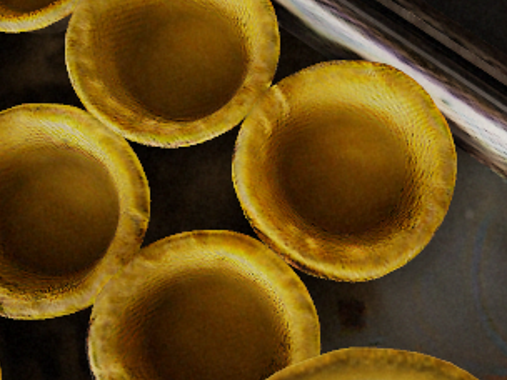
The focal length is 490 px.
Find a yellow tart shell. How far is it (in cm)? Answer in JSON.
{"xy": [322, 160], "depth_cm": 15.6}
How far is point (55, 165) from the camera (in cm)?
15.9
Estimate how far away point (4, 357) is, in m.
0.150
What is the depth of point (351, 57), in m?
0.161
